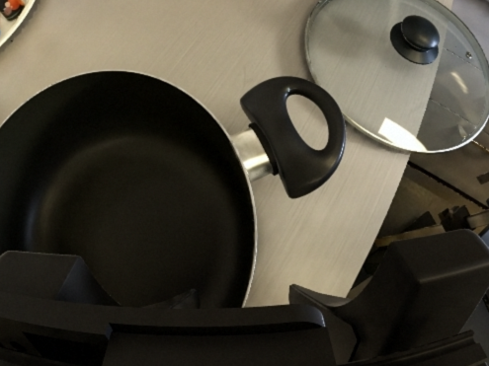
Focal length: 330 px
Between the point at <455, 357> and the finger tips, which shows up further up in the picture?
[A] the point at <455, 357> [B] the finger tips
[B] the finger tips
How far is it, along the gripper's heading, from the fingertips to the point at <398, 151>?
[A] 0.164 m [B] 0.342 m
[A] 0.164 m
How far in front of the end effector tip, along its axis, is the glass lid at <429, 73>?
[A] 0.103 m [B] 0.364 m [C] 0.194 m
[C] 0.194 m
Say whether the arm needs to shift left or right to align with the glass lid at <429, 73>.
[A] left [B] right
[B] right
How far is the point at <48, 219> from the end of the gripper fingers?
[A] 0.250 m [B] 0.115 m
[A] 0.250 m
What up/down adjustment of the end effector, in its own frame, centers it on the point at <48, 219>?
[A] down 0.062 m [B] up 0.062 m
[A] down 0.062 m
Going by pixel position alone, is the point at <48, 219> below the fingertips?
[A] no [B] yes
[A] no
